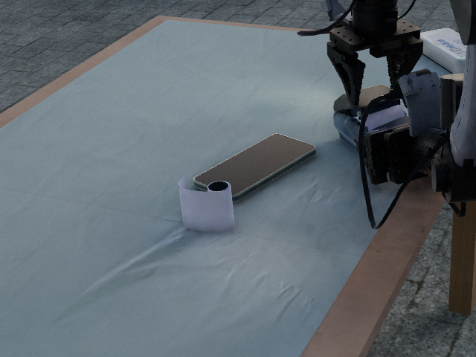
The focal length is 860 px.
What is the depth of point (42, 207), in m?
1.115
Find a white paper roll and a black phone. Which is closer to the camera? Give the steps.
White paper roll: pixel (211, 213), depth ≈ 101.9 cm
Black phone: pixel (248, 166), depth ≈ 114.7 cm
Compare the depths: 101.9 < 114.7
Closer to the camera: white paper roll
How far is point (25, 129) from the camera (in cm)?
133.4
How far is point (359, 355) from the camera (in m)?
0.820
